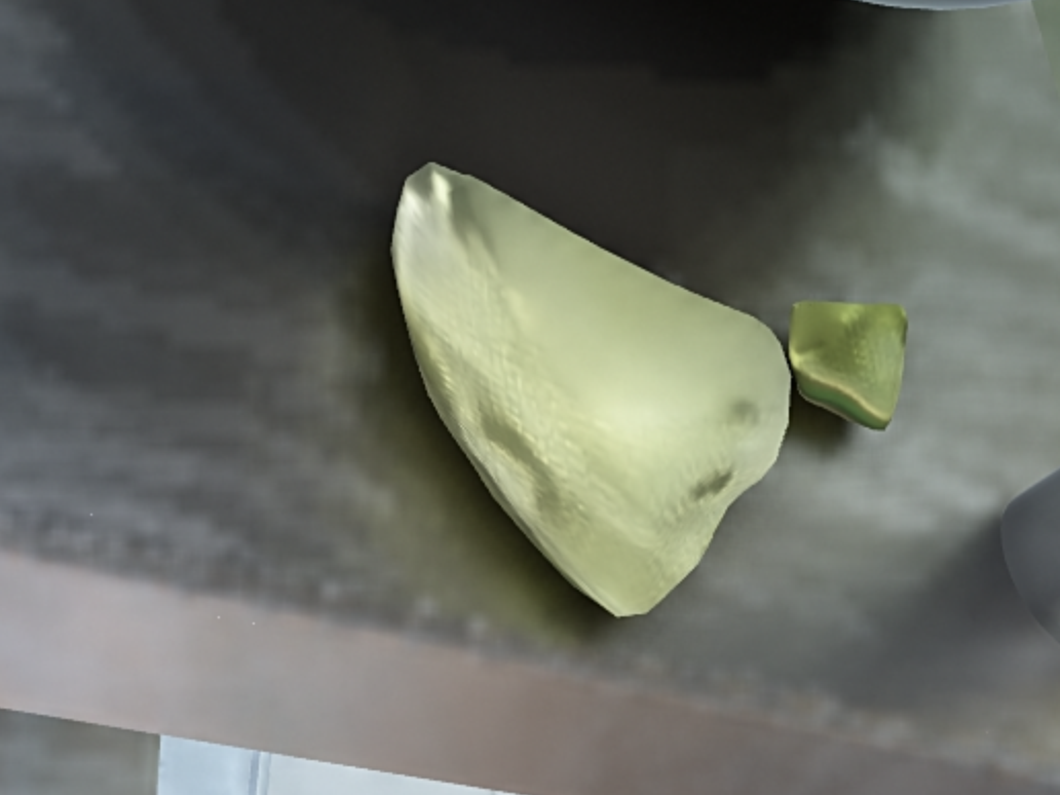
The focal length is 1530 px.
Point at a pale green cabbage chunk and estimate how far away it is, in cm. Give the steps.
Location: (625, 496)
Edge pixels: (406, 327), (741, 494)
Span in the image = sqrt((741 - 406)^2 + (494 - 327)^2) = 374 px
True span ≈ 3.7 cm
Depth = focal length * true span / span in the image = 1530 * 3.7 / 374 = 15.1 cm
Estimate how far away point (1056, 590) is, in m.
0.19
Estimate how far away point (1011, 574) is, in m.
0.19
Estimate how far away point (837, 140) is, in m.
0.22
